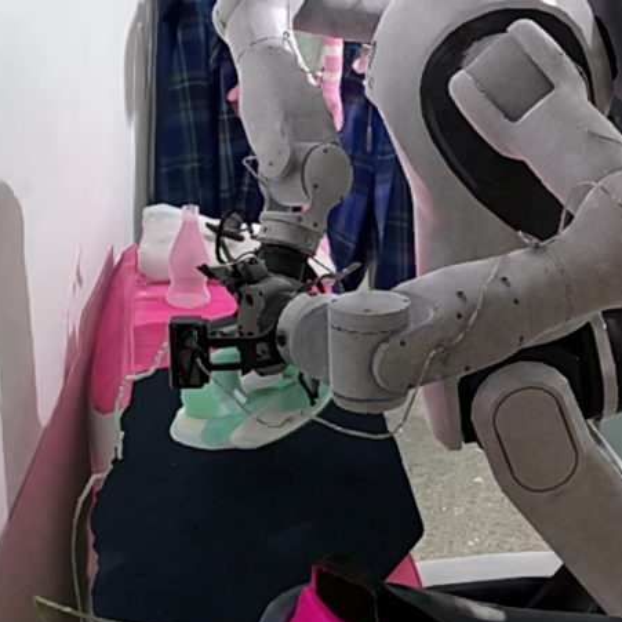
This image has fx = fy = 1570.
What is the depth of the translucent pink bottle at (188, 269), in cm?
239.3
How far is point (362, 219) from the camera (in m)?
2.884
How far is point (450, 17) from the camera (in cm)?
183.3
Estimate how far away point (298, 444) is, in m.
1.993
